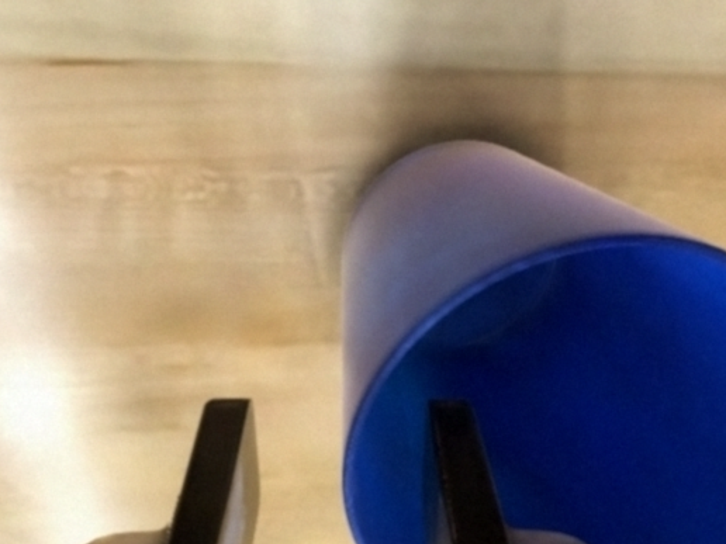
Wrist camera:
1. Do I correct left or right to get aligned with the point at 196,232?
Left, that's it.
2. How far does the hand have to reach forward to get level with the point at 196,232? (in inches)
3 inches more.
